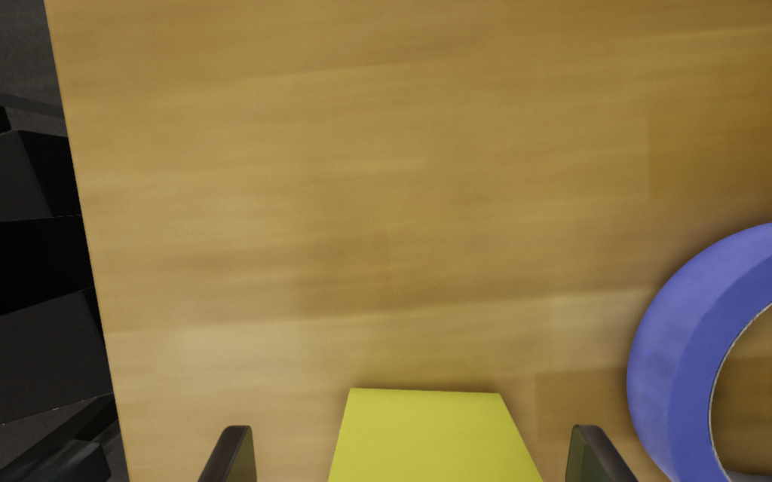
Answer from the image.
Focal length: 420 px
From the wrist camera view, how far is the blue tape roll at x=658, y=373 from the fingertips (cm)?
7.6
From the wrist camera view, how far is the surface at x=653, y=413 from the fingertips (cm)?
7.5
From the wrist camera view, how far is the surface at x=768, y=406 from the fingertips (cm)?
12.6
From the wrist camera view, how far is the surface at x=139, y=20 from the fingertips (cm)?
15.0
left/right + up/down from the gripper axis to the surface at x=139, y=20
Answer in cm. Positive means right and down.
[-8.6, -11.4]
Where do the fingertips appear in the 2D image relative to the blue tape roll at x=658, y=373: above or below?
below
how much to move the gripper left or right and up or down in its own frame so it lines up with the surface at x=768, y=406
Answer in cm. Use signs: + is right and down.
[12.4, 1.0]
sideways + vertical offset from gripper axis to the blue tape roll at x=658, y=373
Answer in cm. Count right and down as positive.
[7.5, -1.0]
